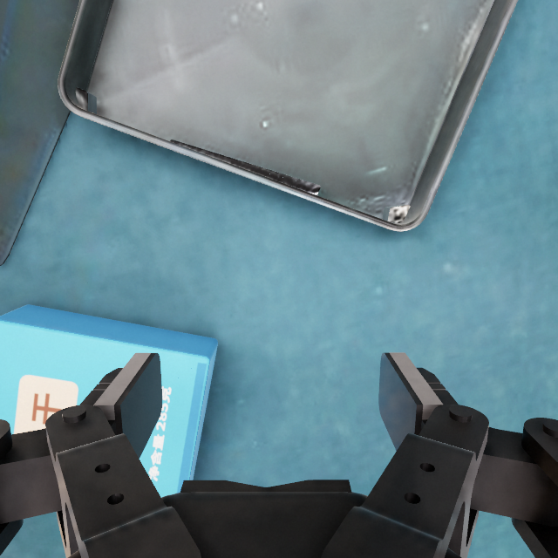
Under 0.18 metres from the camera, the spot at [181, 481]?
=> Nope.
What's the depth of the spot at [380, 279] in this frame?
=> I'd estimate 0.39 metres.
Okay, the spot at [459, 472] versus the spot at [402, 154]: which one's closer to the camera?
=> Should be the spot at [459, 472].
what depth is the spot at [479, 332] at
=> It's about 0.40 metres away.
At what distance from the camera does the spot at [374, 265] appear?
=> Depth: 0.39 metres.
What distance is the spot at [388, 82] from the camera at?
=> Around 0.36 metres.
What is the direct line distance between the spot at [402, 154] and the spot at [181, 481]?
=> I'd say 0.32 metres.
